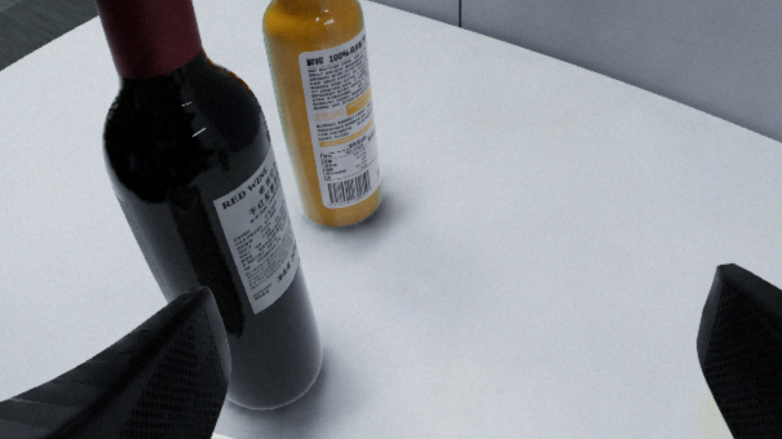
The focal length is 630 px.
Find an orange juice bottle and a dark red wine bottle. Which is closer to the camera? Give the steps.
Orange juice bottle: at (341, 189), depth ≈ 35.5 cm
Dark red wine bottle: at (224, 209), depth ≈ 19.8 cm
Depths: 19.8 < 35.5
Answer: dark red wine bottle
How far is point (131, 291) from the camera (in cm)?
33.7
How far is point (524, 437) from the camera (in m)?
0.272
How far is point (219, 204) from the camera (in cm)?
19.5
